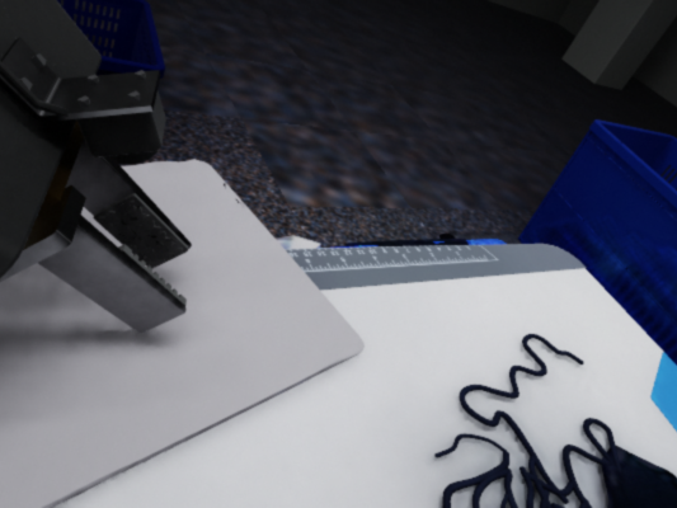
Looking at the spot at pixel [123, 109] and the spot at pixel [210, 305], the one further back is the spot at pixel [210, 305].
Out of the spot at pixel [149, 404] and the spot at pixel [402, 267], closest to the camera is the spot at pixel [149, 404].
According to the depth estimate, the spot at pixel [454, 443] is 264 mm from the camera.
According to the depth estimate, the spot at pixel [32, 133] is 172 mm from the camera.
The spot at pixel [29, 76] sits 178 mm from the camera.
